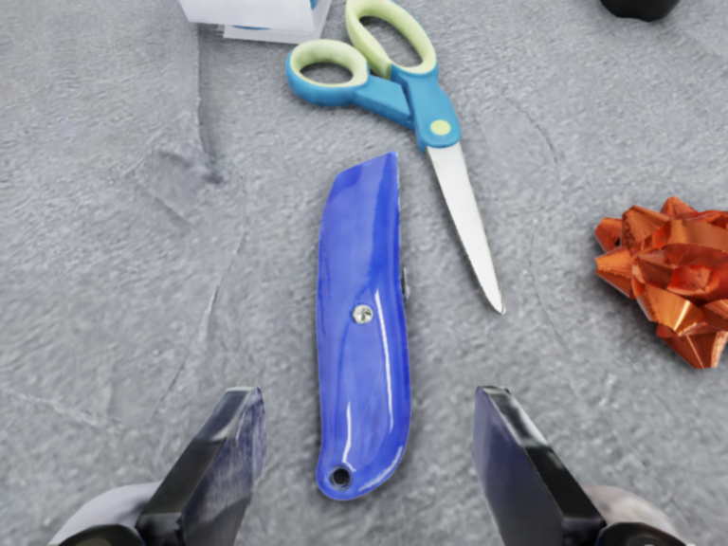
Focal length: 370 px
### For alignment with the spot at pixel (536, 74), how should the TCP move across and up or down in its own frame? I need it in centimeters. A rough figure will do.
right 10 cm, up 12 cm

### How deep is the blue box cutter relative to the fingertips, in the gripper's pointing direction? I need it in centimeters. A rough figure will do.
4 cm

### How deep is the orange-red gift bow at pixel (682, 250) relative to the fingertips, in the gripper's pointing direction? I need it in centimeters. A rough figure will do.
7 cm

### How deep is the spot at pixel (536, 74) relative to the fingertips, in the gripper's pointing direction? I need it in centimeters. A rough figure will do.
15 cm

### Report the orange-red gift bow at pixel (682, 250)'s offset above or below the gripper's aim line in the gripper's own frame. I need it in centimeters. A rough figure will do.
up 3 cm

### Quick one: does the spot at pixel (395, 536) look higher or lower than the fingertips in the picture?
lower

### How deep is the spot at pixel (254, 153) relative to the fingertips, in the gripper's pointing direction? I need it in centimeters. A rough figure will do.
11 cm

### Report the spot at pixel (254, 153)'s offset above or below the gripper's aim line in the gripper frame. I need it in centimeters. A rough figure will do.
up 7 cm

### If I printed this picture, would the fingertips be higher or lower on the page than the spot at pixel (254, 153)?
lower

